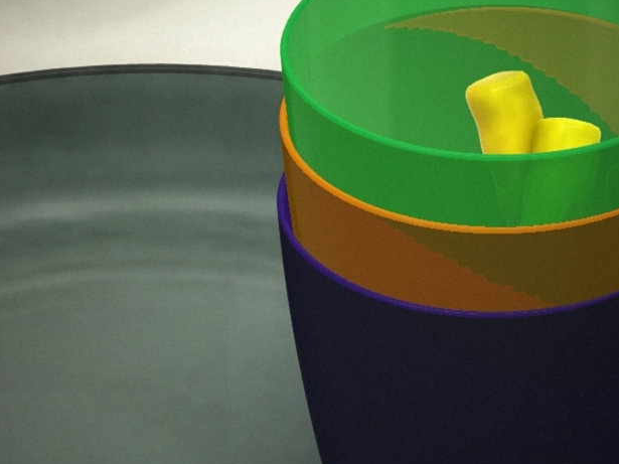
Relative to the camera, is point (513,140) nearer than point (164,225)? Answer in JSON.
Answer: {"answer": true}
What is the depth value of the toy chip @ (500,110) in centimeters? Answer in JSON.
Answer: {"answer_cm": 56.5}
Looking at this photo, is point (126,322) or point (88,63) farther from where the picture was taken? Answer in JSON.
Answer: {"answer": "point (88,63)"}
Estimate the distance between the camera and point (67,385). Measure in centimeters. Answer in JSON.
Answer: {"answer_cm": 64.1}
I want to know how far point (67,385) is from the toy chip @ (500,110). Measure in centimeters. Answer in JSON.
Answer: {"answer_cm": 12.8}
Please compute the straight-line distance between point (164,225) and point (84,95). Measure in centimeters. Answer in JSON.
Answer: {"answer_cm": 3.5}
What's the distance to point (84,95) from the camera position in centimeters? Answer in JSON.
Answer: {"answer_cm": 68.7}
